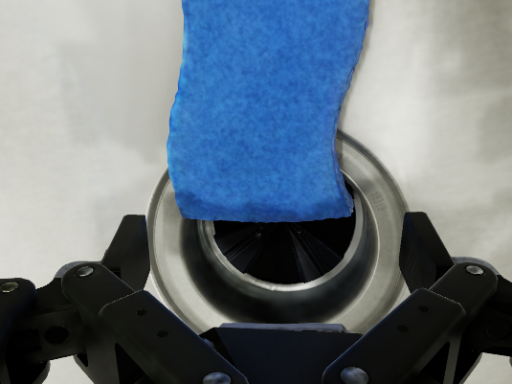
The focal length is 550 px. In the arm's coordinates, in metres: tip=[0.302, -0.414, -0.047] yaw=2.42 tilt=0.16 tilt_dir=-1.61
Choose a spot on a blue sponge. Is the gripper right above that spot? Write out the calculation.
Blue sponge: at (292, 94)
Spot straight below the gripper: (279, 204)
Offset right in the picture ≈ 0.005 m
Offset up in the picture ≈ 0.044 m
Picture right, in the arm's axes = (cos(yaw), sin(yaw)) = (cos(2.42), sin(2.42)) = (-0.751, 0.661)
Picture up, in the arm's axes = (-sin(yaw), cos(yaw)) = (-0.661, -0.751)
Move = offset right × picture right + offset up × picture up = 0.005 × (-0.751, 0.661) + 0.044 × (-0.661, -0.751) = (-0.033, -0.030) m
Goal = tip + move = (0.302, -0.414) + (-0.033, -0.030) = (0.269, -0.444) m
Distance to move = √((-0.033)² + (-0.030)²) = 0.045 m
Lined up (within 0.02 m)? 0.045 ≥ 0.02, so no
